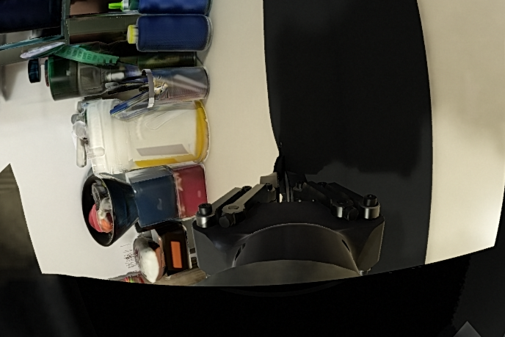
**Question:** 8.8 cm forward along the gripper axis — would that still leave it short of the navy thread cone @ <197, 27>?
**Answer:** Yes

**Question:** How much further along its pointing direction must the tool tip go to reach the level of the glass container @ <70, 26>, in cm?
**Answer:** 11.1 cm

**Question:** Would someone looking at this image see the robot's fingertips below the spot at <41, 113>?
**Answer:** Yes

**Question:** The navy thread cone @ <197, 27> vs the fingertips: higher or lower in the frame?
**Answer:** Higher

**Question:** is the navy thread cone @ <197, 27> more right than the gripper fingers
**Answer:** No

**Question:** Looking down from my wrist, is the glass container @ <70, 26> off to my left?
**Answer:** Yes

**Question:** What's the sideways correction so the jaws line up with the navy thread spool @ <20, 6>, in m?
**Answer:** 0.329 m to the left

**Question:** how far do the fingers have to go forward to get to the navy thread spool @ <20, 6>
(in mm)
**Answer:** 30 mm

